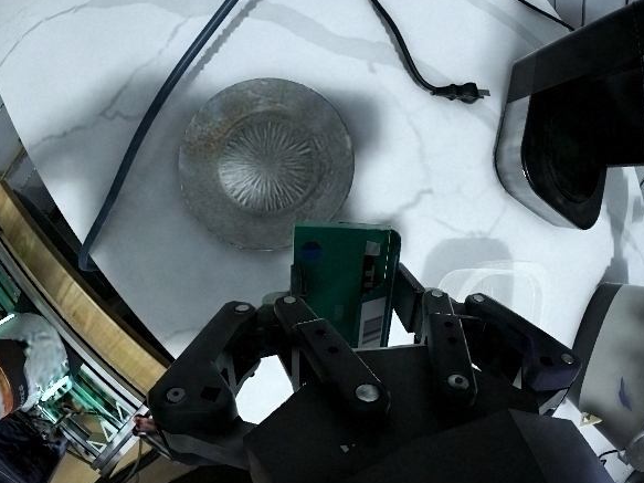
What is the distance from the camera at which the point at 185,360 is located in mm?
79

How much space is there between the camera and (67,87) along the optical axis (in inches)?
8.31

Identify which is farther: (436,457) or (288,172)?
(288,172)

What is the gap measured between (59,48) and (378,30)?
33.3 cm

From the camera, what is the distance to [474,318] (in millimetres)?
117

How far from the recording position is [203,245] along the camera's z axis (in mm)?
247

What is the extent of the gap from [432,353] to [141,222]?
0.813 ft

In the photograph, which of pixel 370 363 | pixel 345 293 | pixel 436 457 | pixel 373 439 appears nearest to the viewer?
pixel 436 457

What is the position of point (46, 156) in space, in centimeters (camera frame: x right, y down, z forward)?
(-27.0, -8.9, 21.6)

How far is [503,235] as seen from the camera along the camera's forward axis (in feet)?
0.923

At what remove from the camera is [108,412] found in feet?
1.314

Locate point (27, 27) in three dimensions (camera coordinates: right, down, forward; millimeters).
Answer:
(-344, -267, 187)

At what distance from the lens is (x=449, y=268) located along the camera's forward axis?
10.90 inches

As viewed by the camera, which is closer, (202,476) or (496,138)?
(496,138)

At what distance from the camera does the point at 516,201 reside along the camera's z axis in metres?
0.280

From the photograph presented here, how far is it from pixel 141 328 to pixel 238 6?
0.529 metres

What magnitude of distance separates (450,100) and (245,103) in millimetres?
183
